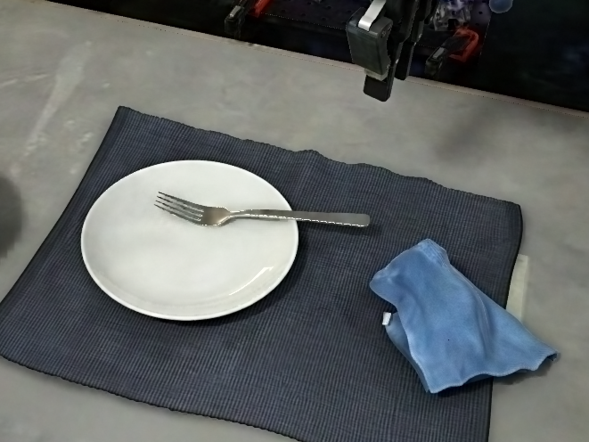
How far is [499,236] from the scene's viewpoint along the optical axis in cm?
98.1

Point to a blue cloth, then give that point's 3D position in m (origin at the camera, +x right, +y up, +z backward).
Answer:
(482, 337), at (0.153, -0.095, -0.840)

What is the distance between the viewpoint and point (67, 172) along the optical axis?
1.021 m

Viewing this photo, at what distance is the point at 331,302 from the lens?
3.010 feet

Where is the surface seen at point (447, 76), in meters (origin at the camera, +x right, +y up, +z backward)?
(0.177, 0.167, -1.197)

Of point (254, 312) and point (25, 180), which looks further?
point (25, 180)

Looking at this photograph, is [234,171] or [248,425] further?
[234,171]

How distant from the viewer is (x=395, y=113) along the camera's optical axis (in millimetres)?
1107

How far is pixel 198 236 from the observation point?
955mm

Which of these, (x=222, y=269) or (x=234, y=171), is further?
(x=234, y=171)

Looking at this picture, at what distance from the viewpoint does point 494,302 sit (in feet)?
2.982

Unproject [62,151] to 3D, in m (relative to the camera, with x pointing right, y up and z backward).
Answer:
(-0.235, 0.071, -1.043)

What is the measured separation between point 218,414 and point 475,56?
0.578 metres

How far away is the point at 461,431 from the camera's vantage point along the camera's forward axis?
0.831 m

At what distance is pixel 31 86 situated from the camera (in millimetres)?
1111

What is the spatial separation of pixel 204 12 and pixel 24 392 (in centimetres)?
59.0

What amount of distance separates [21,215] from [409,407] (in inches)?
16.16

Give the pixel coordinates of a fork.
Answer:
(215,219)

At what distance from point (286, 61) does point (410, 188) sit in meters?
0.239
